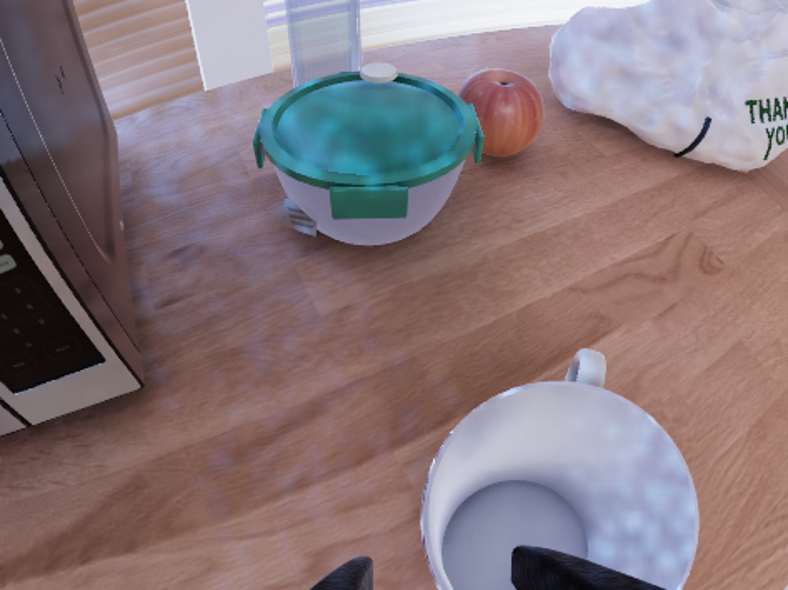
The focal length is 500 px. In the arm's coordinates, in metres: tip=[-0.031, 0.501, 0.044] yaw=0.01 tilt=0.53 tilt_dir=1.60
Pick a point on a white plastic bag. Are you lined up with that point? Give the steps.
White plastic bag: pixel (675, 85)
Spot straight below the gripper: (437, 576)
Error right in the picture ≈ 0.253 m
Error up in the picture ≈ 0.340 m
Picture right, in the arm's axes = (cos(yaw), sin(yaw)) = (cos(0.01), sin(0.01)) = (1.000, 0.010)
Picture up, in the arm's axes = (-sin(yaw), cos(yaw)) = (-0.010, 1.000)
Move = error right * picture right + error up * picture up = 0.253 * (1.000, 0.010) + 0.340 * (-0.010, 1.000) = (0.250, 0.343) m
New position = tip + move = (-0.031, 0.501) + (0.250, 0.343) = (0.219, 0.844) m
Length of the move = sqrt(0.250^2 + 0.343^2) = 0.424 m
Lined up (within 0.02 m)? 0.424 >= 0.02, so no
